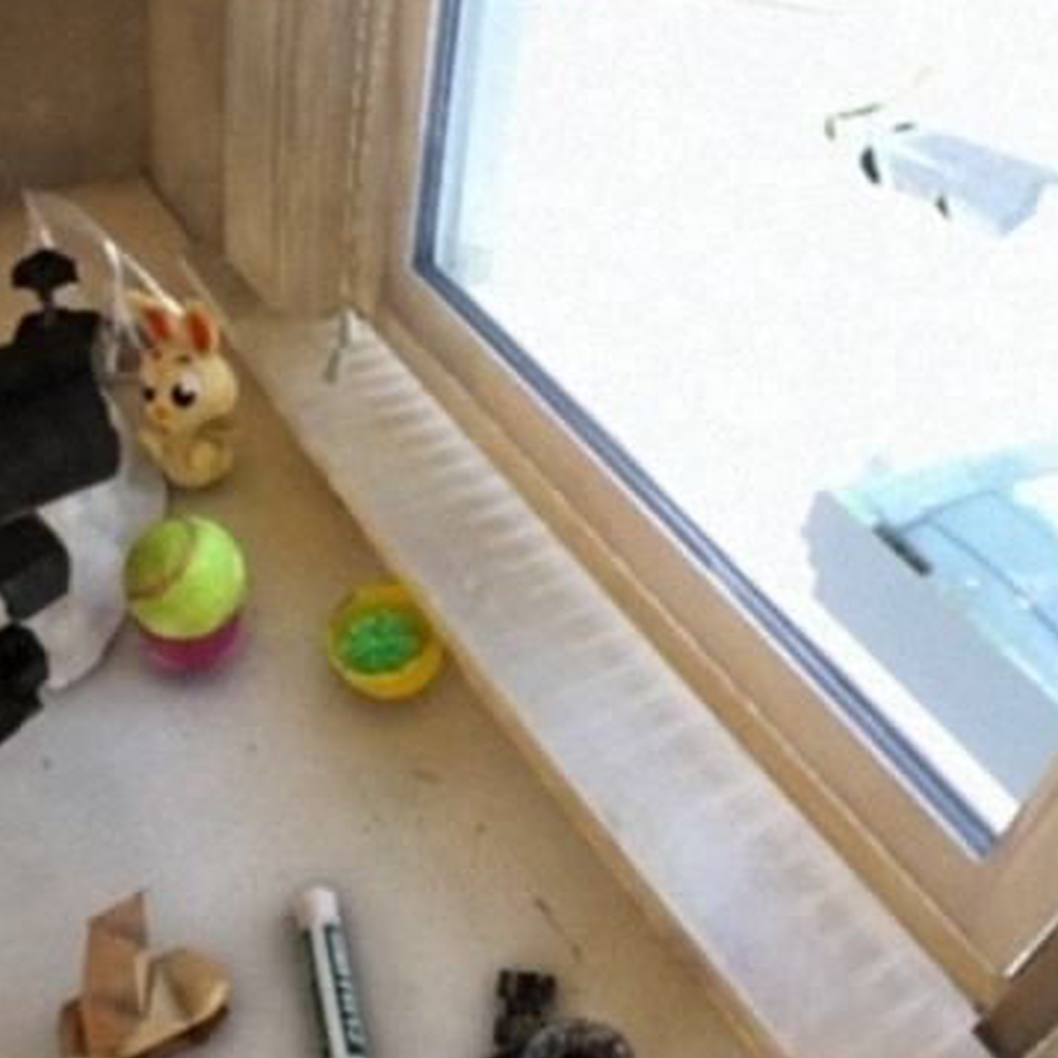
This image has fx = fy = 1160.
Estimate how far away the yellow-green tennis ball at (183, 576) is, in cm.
57.0
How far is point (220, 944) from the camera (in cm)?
47.4
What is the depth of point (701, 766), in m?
0.503
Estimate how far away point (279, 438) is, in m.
0.733
